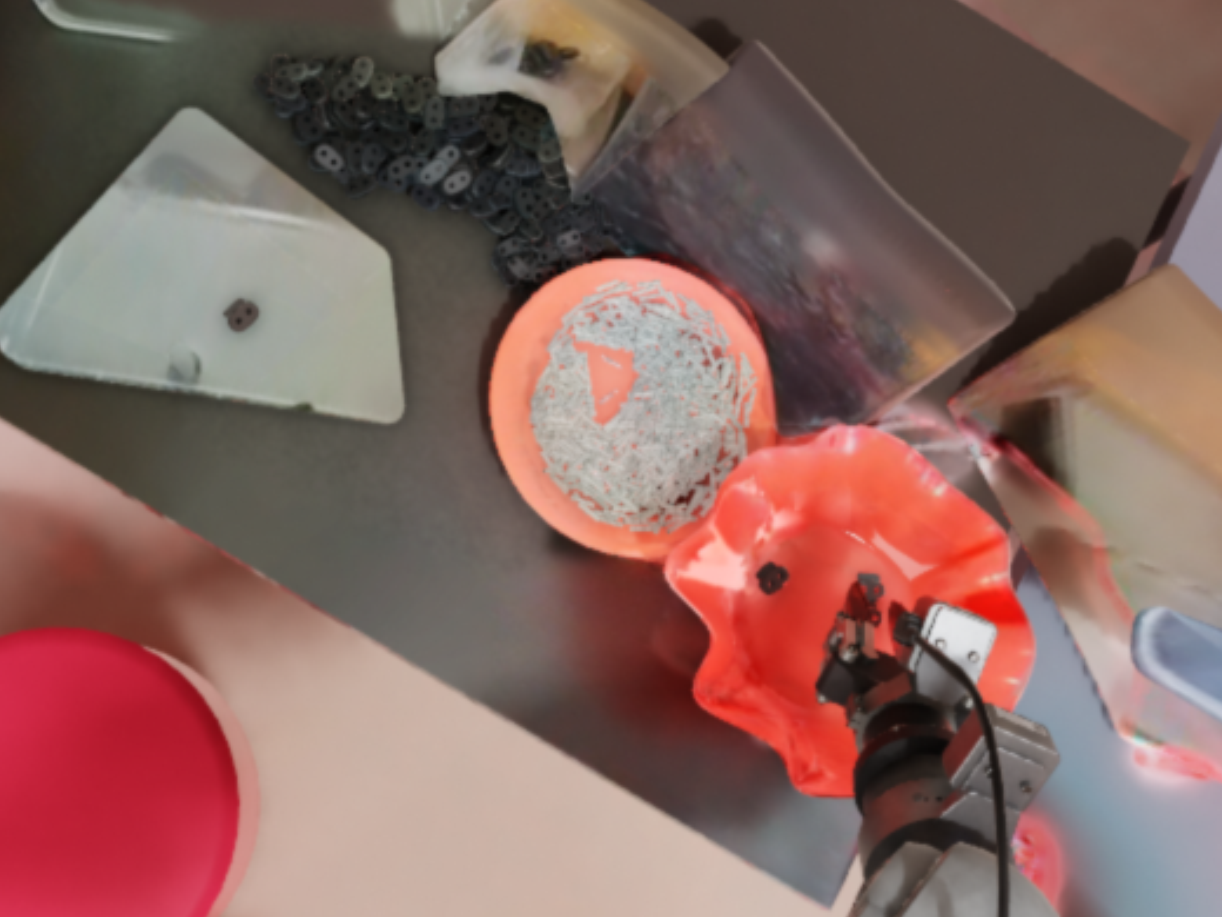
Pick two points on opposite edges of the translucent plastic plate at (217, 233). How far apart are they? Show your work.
Physical size ≈ 17.7 cm
Edges: (193, 394), (233, 134)
Size in pixels = √((233 - 193)² + (394 - 134)²) = 263 px
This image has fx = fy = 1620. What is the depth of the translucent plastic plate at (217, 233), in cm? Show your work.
Depth = focal length × physical size / size in pixels = 1620 × 17.7 / 263 = 109.0 cm
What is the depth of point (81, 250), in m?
1.035
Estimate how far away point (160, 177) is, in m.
1.054
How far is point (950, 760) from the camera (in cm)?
80.4
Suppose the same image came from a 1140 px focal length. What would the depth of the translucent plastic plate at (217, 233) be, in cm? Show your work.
Depth = focal length × physical size / size in pixels = 1140 × 17.7 / 263 = 76.7 cm
